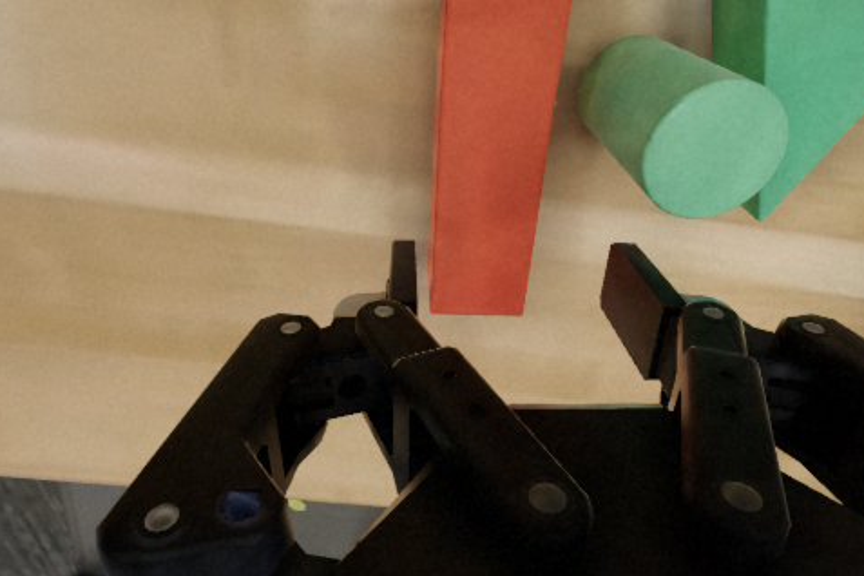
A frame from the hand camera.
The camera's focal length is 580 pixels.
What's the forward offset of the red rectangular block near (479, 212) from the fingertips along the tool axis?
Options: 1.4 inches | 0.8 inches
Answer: 1.4 inches
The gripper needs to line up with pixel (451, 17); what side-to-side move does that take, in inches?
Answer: 0.6 inches to the left
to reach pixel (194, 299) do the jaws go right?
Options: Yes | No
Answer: No
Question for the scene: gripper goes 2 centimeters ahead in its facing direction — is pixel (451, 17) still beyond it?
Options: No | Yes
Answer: Yes
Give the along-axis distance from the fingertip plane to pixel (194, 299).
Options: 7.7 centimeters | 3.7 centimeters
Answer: 7.7 centimeters
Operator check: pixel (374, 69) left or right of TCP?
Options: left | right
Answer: left
